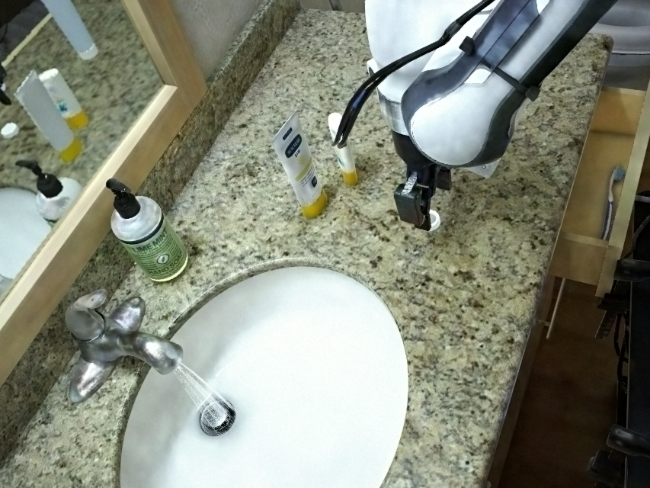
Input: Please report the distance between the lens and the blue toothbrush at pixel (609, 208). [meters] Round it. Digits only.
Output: 1.04
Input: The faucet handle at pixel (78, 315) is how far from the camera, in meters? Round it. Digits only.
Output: 0.81
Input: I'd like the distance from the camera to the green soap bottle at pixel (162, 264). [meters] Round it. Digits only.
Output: 0.90
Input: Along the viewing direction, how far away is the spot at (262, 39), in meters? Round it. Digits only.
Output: 1.16
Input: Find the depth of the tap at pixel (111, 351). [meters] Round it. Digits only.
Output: 0.83
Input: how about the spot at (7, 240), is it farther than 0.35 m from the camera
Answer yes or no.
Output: Yes.
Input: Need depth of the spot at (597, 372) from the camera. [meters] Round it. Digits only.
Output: 1.61
